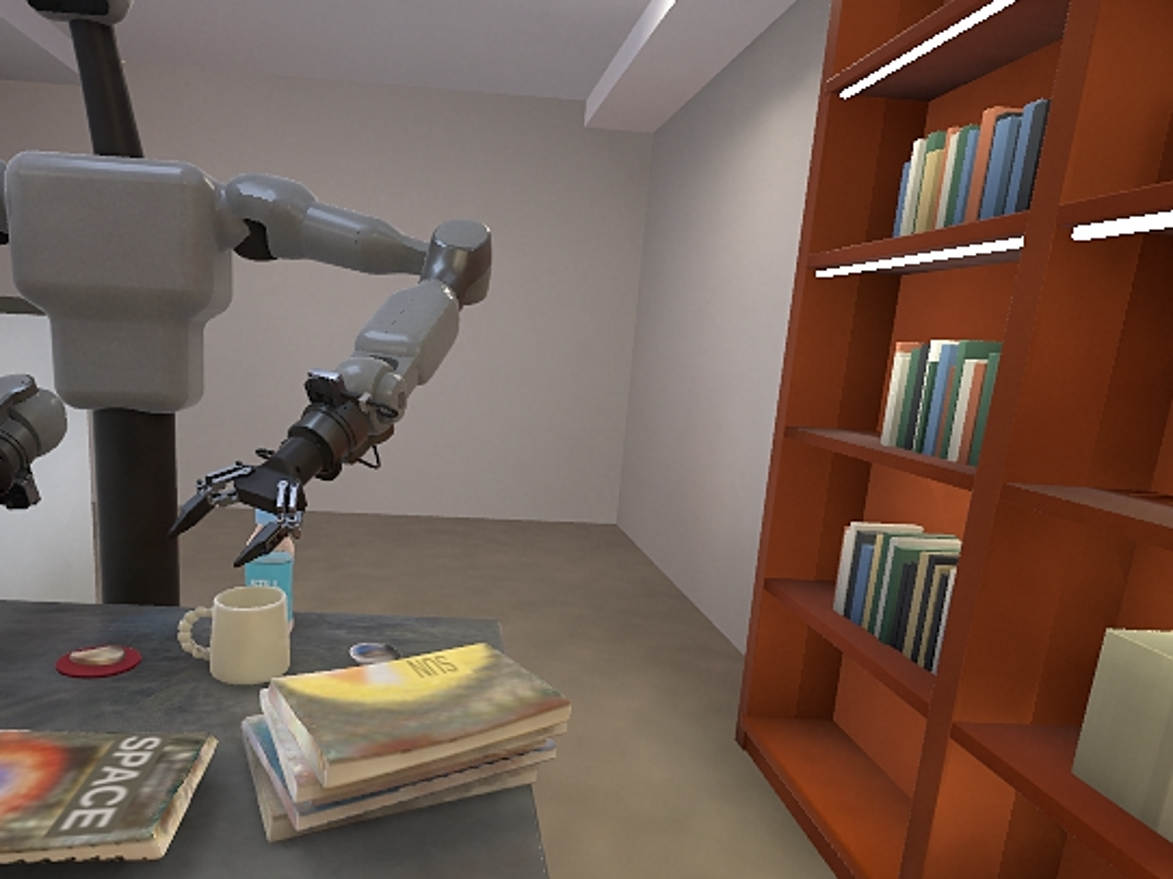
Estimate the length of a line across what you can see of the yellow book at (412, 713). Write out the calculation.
Actual size ≈ 20.9 cm
Edges: (292, 734), (556, 690)
Size in the image = √((556 - 292)² + (734 - 690)²) = 268 px
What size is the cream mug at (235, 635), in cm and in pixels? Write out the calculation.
Actual size ≈ 12.6 cm
Edges: (178, 635), (290, 635)
Size in the image = 290 - 178 = 112 px
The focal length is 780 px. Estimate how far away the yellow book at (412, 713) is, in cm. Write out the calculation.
Depth = focal length × actual size / size in the image = 780 × 20.9 / 268 = 60.8 cm
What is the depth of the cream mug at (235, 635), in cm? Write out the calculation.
Depth = focal length × actual size / size in the image = 780 × 12.6 / 112 = 87.8 cm
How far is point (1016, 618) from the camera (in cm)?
134.8
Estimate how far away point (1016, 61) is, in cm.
167.8
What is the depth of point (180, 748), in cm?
64.4
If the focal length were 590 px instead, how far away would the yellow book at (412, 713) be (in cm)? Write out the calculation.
Depth = focal length × actual size / size in the image = 590 × 20.9 / 268 = 46.0 cm
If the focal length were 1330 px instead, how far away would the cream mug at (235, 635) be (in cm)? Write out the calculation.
Depth = focal length × actual size / size in the image = 1330 × 12.6 / 112 = 149.6 cm
